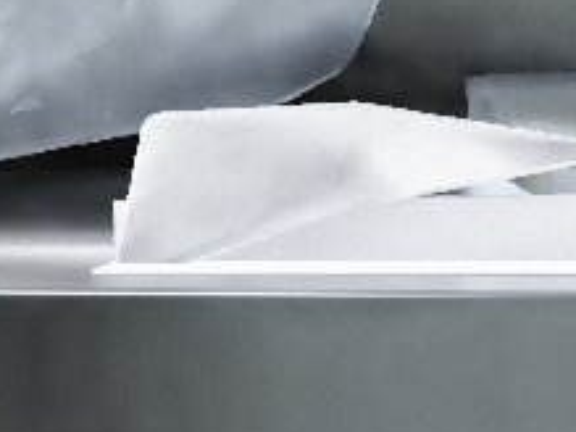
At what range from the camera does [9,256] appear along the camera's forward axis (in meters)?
0.24

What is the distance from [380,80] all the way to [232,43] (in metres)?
0.26

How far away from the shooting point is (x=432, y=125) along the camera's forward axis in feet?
0.68

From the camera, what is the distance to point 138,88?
25.0cm

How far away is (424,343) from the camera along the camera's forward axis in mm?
190

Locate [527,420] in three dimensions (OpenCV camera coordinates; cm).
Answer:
(3.2, 2.8, 18.9)

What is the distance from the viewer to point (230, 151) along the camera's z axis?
0.704 feet

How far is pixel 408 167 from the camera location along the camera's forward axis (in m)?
0.21

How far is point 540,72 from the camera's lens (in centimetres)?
47.3

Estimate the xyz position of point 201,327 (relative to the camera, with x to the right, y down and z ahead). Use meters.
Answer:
(-0.013, 0.016, 0.197)

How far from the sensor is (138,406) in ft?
0.66

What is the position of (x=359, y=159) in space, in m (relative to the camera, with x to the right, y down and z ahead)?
(0.011, -0.009, 0.209)

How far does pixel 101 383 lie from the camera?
0.20m
